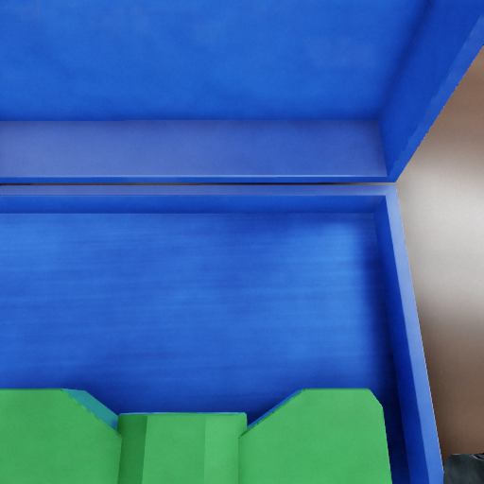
### sideways move needed to align with the spot at pixel [163, 363]? (Unit: cm)
0.7 centimetres to the left

### Aligning with the spot at pixel [65, 187]. Lateral correction? Vertical correction? (Unit: cm)
3.1 centimetres to the left, then 3.9 centimetres up

### Current distance from fingertips to the spot at pixel [22, 299]? (Unit: cm)
5.0 centimetres

### What distance along the pointing axis separates the jaws from the spot at pixel [163, 363]? (Unit: cm)
1.8 centimetres

